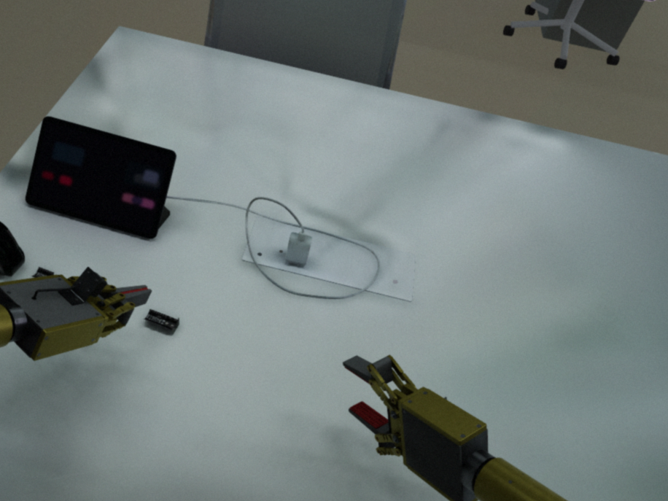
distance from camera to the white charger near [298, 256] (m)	1.037
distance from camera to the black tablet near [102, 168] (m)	1.017
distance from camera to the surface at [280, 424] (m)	0.856
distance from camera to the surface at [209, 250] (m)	1.041
